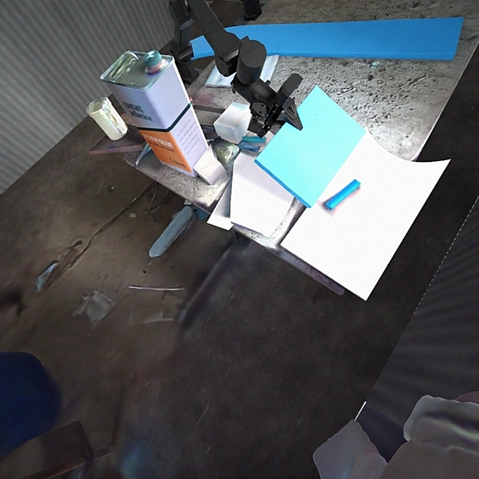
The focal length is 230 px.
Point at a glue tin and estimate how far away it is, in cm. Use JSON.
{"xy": [178, 125], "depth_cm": 61.6}
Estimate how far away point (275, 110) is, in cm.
57.1
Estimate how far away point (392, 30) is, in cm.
80.8
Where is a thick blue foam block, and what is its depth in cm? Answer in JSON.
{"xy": [325, 144], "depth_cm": 60.0}
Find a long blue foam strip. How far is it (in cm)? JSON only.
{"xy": [304, 45], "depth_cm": 89.1}
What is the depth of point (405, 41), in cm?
77.4
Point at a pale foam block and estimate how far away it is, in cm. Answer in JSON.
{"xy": [206, 162], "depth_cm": 73.0}
